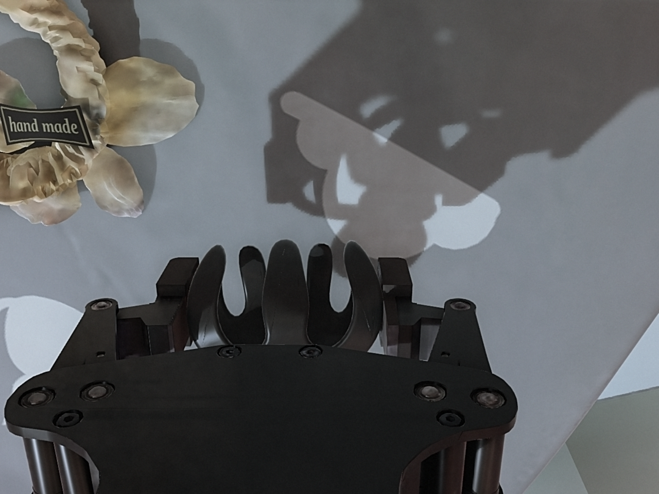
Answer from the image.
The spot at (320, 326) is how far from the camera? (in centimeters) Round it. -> 19 centimeters.
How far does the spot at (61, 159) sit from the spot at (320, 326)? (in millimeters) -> 91 millimeters.
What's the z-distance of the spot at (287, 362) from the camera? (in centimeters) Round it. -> 13 centimeters.
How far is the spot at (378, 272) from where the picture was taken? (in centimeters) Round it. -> 18 centimeters.
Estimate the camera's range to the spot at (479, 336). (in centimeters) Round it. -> 14 centimeters.
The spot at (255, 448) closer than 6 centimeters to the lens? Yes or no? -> No.
